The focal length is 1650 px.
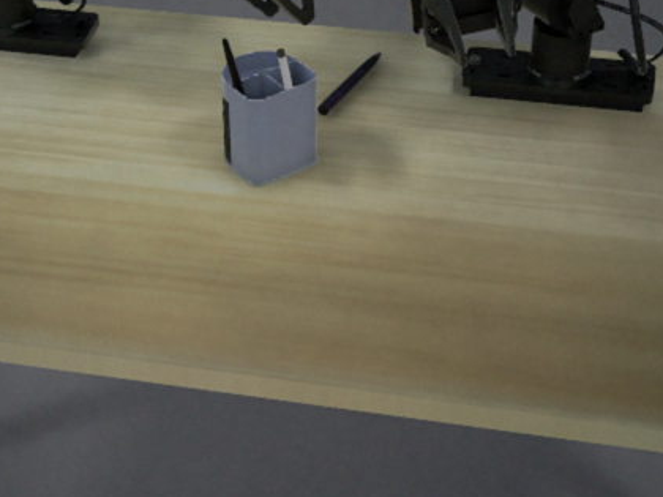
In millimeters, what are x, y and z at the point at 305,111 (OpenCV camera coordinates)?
(-26, -134, 1613)

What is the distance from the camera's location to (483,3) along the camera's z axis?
4.955 feet

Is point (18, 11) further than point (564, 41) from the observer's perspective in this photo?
Yes

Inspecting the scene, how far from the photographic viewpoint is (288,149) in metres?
1.625

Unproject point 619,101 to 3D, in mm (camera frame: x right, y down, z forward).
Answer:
(299, -153, 1731)

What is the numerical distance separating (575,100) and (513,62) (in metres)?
0.082

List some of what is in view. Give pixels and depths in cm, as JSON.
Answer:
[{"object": "dark blue pen", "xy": [360, 74], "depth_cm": 177.8}]

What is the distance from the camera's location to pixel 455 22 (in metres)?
1.458

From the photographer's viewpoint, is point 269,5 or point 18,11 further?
point 18,11

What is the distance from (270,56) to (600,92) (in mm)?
351

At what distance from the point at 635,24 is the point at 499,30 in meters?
0.214

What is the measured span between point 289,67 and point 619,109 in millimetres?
361

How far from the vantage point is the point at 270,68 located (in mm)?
1653

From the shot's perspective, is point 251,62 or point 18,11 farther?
point 18,11

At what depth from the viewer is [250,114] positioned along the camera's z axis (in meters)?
1.580

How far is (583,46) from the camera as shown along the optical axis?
1717 mm

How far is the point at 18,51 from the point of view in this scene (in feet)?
6.032

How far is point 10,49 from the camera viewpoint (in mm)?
1839
